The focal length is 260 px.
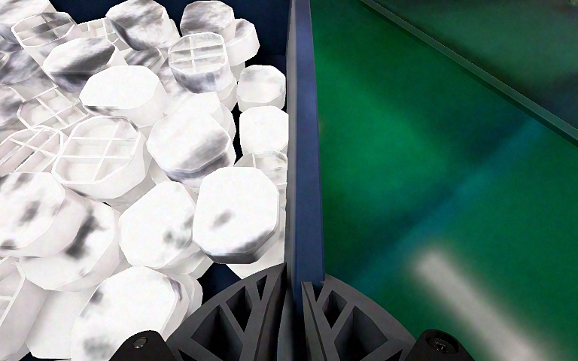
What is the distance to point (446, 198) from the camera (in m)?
0.235

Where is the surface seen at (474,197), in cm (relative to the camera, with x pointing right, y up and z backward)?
(16.6, -1.5, -23.5)

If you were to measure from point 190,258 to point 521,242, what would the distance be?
10.06 inches

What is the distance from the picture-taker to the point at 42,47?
0.185 metres

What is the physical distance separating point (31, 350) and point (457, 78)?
16.34 inches

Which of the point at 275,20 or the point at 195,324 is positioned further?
the point at 275,20

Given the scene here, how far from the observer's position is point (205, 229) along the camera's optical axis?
11.7 centimetres

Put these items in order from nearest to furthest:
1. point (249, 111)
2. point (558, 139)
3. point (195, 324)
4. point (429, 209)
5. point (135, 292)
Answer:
point (195, 324), point (135, 292), point (249, 111), point (429, 209), point (558, 139)

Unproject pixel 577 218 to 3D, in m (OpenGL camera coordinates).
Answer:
(0.247, -0.033, -0.226)

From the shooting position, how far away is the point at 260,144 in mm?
185

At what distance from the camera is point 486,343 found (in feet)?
0.602

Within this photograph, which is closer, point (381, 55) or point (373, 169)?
point (373, 169)

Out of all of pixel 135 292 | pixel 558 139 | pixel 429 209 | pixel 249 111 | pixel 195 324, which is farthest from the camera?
pixel 558 139

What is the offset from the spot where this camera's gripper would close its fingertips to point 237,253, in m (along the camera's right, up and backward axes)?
(-0.023, 0.016, 0.004)

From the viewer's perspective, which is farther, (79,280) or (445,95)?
(445,95)

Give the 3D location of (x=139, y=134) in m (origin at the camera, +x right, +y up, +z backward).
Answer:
(-0.082, 0.025, -0.145)

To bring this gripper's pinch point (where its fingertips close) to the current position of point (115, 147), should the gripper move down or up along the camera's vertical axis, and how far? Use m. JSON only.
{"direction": "up", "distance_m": 0.066}

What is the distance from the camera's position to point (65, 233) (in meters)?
0.127

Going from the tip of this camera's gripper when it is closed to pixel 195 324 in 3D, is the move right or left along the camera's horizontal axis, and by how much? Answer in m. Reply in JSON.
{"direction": "left", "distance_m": 0.025}

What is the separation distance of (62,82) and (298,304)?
209mm

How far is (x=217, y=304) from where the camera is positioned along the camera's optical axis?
0.247 ft

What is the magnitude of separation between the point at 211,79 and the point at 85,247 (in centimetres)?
12.1

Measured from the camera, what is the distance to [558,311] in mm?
192

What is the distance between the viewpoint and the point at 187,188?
141 millimetres

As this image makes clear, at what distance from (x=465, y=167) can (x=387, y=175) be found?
0.076m

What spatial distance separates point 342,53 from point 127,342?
0.347m

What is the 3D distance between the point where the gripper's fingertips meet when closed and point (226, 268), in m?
0.057
